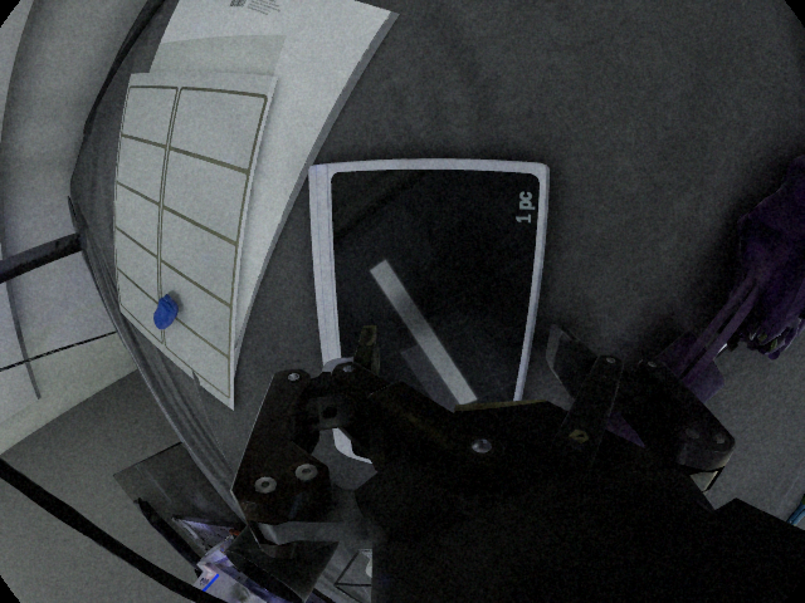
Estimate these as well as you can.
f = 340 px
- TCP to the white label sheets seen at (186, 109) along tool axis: 2.7in.
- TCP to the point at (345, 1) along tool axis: 1.1in.
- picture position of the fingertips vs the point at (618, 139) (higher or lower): Lower.
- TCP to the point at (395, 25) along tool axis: 0.8in.
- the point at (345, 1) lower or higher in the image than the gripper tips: Higher.
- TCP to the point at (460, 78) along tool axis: 0.4in.
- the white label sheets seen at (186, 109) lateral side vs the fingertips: Left.
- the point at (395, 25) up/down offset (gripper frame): Up 6.5in.
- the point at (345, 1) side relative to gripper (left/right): Left.
